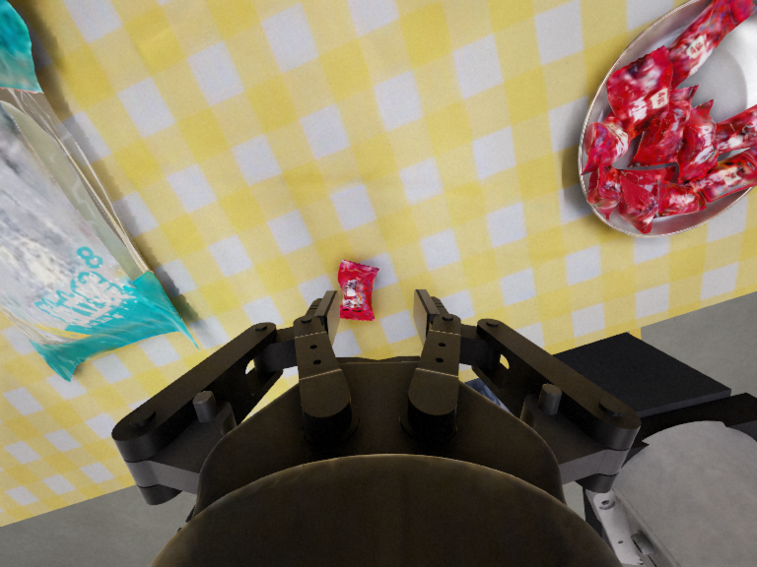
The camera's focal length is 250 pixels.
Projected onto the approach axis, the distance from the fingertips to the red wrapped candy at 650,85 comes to 3.6 centimetres.
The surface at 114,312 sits 19.8 centimetres from the gripper's fingertips.
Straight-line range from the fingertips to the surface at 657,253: 24.0 centimetres.
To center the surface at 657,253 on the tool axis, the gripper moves 23.3 centimetres to the right and 2.0 centimetres up.
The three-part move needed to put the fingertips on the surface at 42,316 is 24.4 centimetres to the left, 1.8 centimetres down and 2.5 centimetres forward.
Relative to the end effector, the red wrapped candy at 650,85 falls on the right.
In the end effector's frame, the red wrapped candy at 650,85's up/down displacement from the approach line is 12.8 centimetres up.
